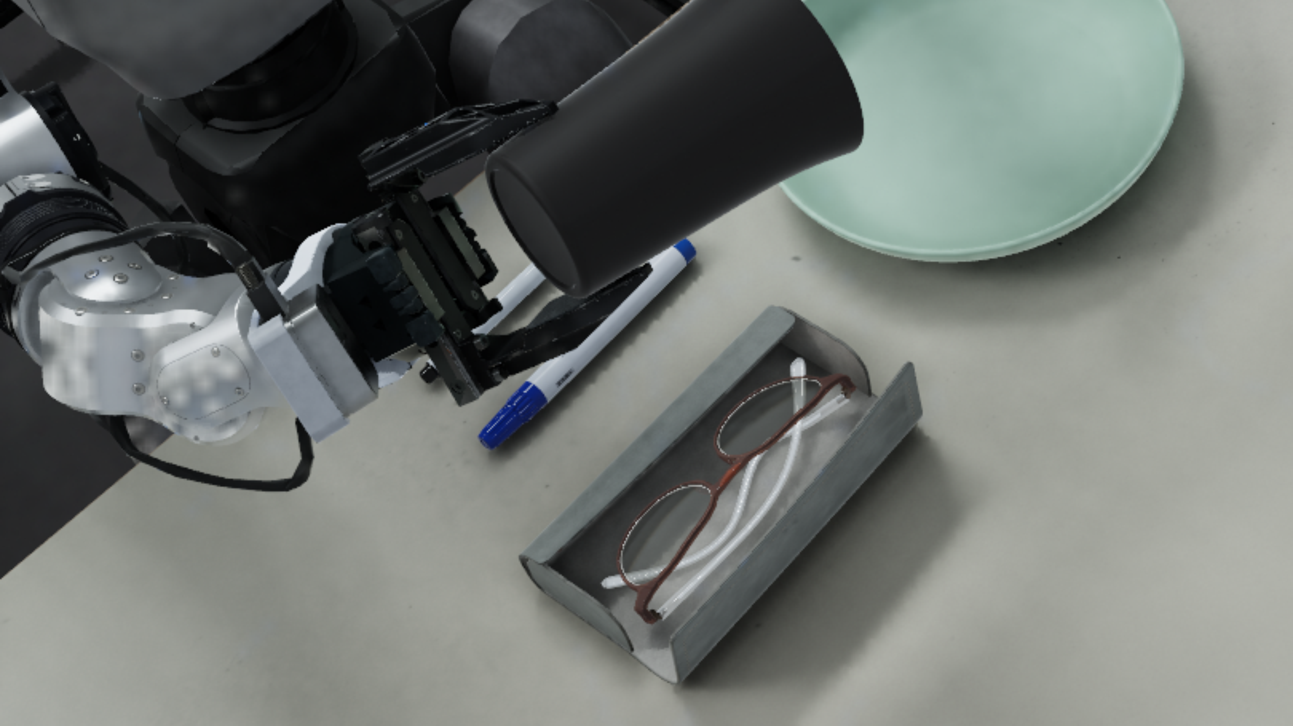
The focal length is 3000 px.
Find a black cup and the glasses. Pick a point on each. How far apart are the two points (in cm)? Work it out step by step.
Black cup: pixel (751, 72), depth: about 107.3 cm
Glasses: pixel (685, 508), depth: about 122.9 cm
Gap in the image plane: about 17.9 cm
Depth gap = 122.9 - 107.3 = 15.6 cm
Total distance = sqrt(gap in the image plane^2 + depth gap^2) = sqrt(17.9^2 + 15.6^2) = 23.7 cm
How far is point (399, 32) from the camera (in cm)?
153.4
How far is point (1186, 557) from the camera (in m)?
1.198
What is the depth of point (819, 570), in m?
1.225
